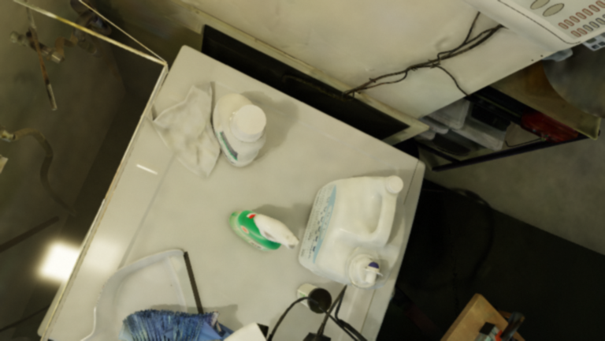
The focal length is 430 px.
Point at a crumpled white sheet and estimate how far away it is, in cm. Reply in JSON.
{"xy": [191, 137], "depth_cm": 97.4}
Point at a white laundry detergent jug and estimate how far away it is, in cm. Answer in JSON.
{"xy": [331, 245], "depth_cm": 84.3}
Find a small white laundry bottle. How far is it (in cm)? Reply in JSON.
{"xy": [243, 151], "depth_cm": 85.7}
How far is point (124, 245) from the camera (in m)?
0.91
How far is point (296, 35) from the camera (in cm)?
100.6
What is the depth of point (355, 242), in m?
0.84
